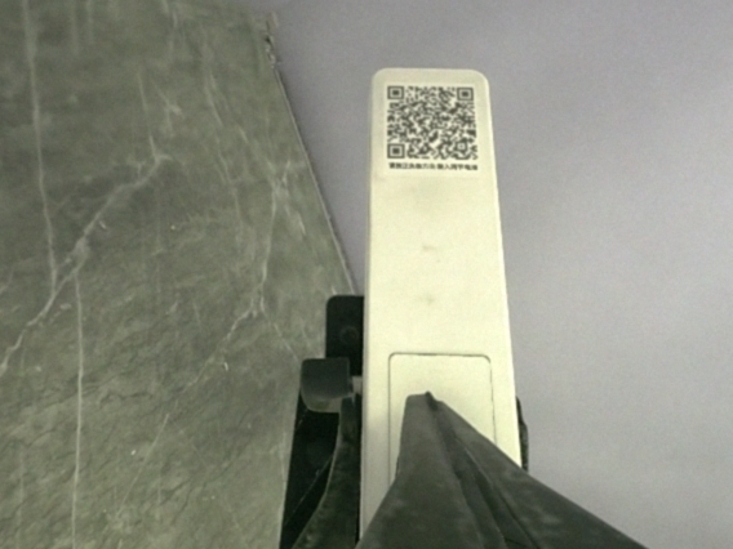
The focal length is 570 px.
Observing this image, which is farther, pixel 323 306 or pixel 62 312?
pixel 323 306

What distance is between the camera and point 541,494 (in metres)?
0.07

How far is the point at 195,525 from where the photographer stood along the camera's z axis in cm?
51.5

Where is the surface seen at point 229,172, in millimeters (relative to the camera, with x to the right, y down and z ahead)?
(-162, -121, 656)

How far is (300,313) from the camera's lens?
0.70 m

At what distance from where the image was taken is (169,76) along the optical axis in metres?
0.61

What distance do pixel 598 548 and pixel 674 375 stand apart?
73.1 cm

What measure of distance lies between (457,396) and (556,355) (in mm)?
668

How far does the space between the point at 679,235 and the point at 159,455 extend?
23.35 inches

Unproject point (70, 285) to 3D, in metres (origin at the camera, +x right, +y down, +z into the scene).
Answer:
(-0.250, 0.009, 0.469)

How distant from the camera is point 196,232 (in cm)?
59.4

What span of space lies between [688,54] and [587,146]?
0.13 m

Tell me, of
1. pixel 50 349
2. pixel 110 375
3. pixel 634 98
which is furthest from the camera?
pixel 634 98

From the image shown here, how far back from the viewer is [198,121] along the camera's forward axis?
63.3 centimetres

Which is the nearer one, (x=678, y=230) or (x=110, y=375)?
(x=110, y=375)

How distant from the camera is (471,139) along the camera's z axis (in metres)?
0.16

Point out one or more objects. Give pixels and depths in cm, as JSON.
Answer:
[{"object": "white remote control", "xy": [439, 300], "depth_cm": 14.2}]

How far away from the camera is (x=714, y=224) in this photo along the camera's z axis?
63.0 centimetres
